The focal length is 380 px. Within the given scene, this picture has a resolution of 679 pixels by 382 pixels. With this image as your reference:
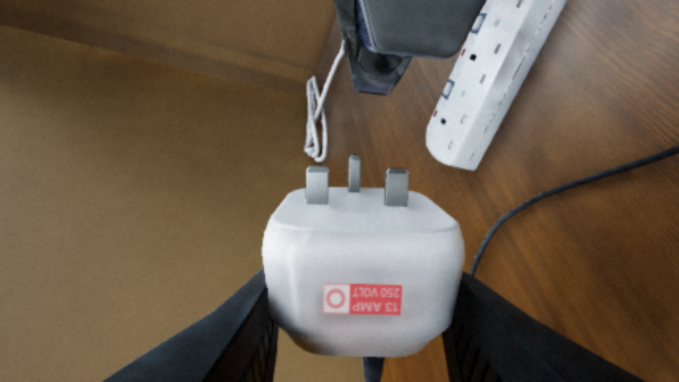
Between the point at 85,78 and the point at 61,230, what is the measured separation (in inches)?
12.44

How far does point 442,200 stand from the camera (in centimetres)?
34.3

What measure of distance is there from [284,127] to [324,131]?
0.309ft

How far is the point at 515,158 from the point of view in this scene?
274mm

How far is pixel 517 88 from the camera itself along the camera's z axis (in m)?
0.279

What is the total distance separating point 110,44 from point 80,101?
0.176 meters

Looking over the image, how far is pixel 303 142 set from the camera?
0.697 meters

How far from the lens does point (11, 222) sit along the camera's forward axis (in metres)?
0.403

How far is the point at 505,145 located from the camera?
0.932ft

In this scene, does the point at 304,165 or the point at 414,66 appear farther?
the point at 304,165

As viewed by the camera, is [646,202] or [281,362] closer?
[646,202]

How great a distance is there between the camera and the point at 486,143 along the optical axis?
29.8 centimetres

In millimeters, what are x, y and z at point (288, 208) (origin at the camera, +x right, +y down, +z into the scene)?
(-13, 5, 100)

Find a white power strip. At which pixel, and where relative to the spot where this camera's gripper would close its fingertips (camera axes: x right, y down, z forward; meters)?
(472, 106), offset (0.094, -0.090, 0.172)

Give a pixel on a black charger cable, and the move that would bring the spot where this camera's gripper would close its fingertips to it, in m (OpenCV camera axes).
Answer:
[669,153], offset (0.147, -0.044, 0.063)

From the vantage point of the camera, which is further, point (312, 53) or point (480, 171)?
point (312, 53)

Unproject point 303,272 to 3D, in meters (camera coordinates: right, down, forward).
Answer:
(-0.008, 0.018, 0.083)

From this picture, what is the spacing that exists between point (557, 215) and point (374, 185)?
252 millimetres

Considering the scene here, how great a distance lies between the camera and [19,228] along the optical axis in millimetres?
401

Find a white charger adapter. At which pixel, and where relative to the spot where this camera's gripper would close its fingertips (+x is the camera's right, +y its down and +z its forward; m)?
[321,235], offset (-0.010, -0.017, -0.032)
